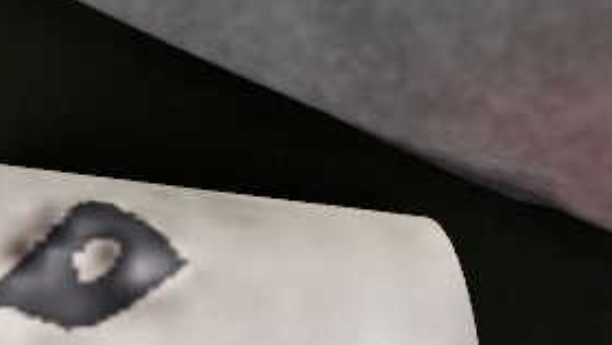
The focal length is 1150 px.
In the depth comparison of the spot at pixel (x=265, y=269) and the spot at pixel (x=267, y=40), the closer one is the spot at pixel (x=265, y=269).
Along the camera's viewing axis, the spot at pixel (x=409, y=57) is 6 in out.
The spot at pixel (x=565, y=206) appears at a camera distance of 7 in.
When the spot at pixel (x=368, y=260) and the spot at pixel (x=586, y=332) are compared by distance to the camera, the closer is the spot at pixel (x=368, y=260).
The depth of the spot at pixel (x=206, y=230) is 6 in.
